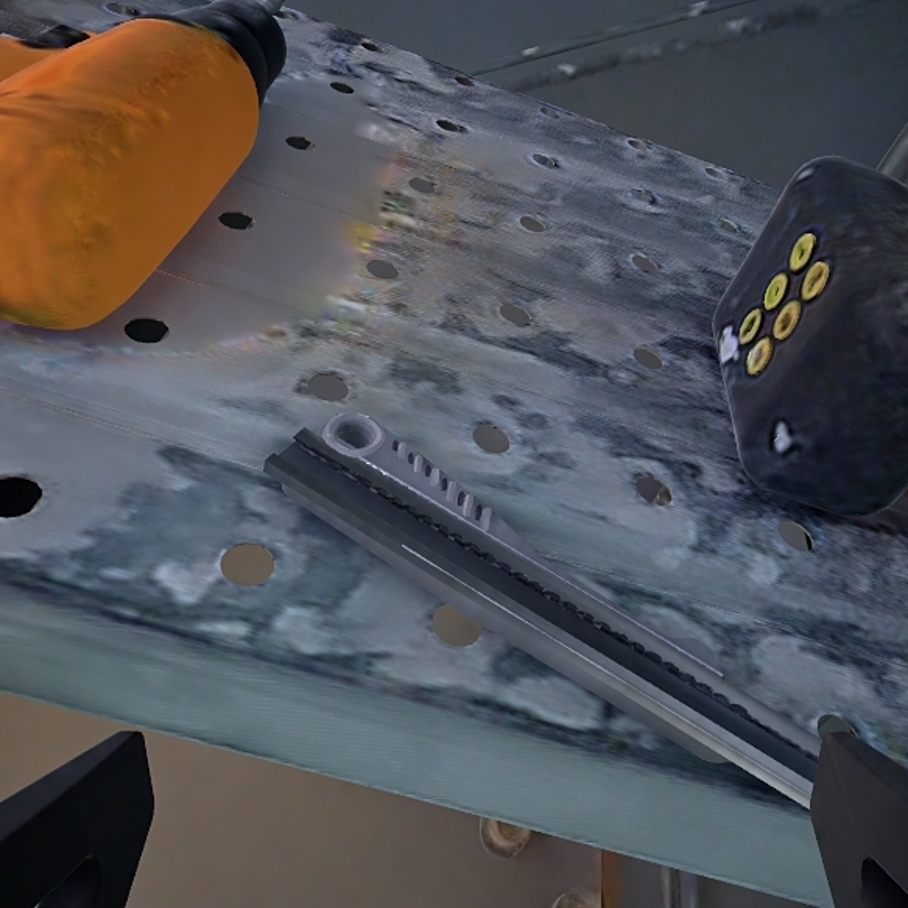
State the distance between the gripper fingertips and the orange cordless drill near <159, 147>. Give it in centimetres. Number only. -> 18.3
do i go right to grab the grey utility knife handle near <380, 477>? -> no
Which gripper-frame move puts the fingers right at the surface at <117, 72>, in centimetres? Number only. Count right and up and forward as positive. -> (-10.1, 9.2, 15.4)
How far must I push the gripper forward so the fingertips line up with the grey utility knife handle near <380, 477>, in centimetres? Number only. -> 10.3
